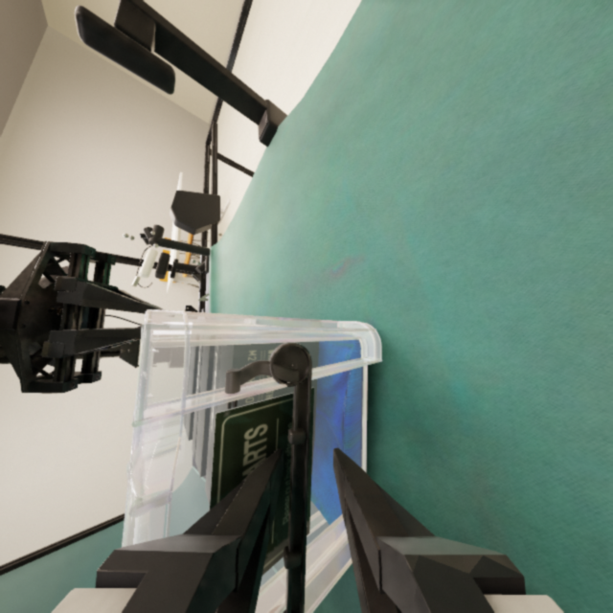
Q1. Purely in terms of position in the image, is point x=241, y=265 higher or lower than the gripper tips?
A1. In the image, point x=241, y=265 appears higher than the gripper tips.

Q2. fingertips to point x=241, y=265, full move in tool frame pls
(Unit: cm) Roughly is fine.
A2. Using the gripper's own axes, the move from the fingertips to point x=241, y=265 is 15 cm to the left, 22 cm up and 35 cm forward.

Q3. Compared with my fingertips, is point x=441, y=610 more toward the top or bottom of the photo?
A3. Point x=441, y=610 is closer to the bottom edge than the fingertips.

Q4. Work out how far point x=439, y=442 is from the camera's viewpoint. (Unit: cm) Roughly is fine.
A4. Maybe 14 cm.

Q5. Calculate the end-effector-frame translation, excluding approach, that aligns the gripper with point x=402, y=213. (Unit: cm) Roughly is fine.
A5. 9 cm to the right and 18 cm up should do it.

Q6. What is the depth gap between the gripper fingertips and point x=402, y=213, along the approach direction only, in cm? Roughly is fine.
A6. 5 cm in the pointing direction.

